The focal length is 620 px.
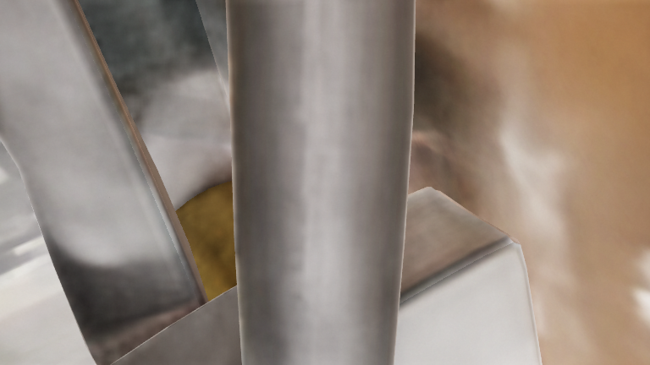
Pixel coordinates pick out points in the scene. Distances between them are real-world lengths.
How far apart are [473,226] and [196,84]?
49.3cm

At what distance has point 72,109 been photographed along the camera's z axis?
0.159 m

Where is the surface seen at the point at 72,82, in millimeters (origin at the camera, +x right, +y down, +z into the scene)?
(-63, -25, 155)

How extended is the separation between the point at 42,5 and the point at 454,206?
4.84 inches

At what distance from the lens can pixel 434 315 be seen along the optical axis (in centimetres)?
16.0

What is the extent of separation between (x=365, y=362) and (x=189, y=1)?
53.0 cm

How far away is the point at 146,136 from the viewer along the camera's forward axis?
624mm

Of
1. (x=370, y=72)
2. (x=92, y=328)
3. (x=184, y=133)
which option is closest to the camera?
(x=370, y=72)

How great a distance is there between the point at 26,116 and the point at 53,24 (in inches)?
1.15

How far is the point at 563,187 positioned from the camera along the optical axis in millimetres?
199

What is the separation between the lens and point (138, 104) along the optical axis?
0.608m

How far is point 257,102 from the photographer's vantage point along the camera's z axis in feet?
0.327

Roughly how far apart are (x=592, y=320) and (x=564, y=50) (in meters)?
0.097

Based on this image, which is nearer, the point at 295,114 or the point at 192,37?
the point at 295,114

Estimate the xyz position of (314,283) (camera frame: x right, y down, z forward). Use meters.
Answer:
(-0.002, 0.018, 0.108)

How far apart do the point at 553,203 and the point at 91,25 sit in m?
0.481

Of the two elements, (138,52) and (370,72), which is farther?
(138,52)

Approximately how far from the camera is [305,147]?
100mm

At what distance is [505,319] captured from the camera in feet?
0.563

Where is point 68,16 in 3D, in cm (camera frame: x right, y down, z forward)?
(-6.1, -4.0, 14.7)

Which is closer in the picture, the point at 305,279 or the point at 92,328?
the point at 305,279

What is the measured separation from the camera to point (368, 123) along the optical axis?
10.0 centimetres

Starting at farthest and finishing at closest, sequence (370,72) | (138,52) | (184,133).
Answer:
(184,133)
(138,52)
(370,72)
